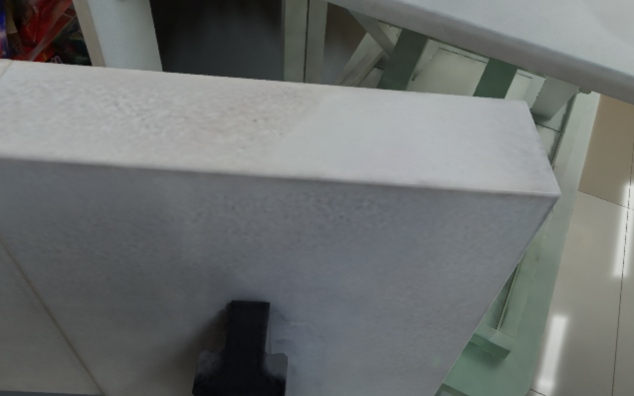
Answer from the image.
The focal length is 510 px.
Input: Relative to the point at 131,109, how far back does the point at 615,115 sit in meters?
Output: 1.503 m
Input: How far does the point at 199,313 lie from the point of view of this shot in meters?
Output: 0.081 m
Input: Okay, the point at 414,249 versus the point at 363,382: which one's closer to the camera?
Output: the point at 414,249
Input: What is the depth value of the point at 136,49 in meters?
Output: 0.496 m
